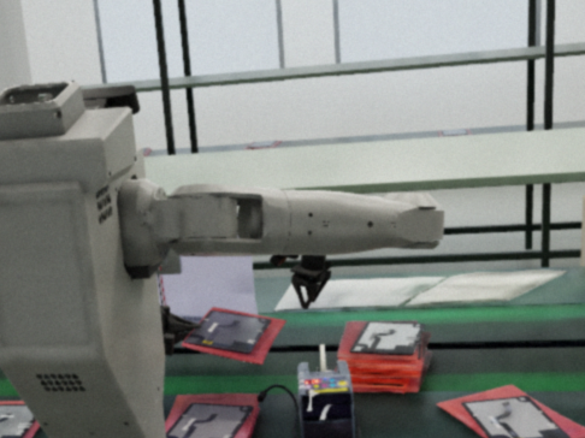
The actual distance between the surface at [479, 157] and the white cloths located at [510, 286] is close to 72 cm.
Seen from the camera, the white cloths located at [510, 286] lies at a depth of 298 cm.
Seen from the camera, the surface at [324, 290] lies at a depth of 307 cm.
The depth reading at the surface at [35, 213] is 139 cm.
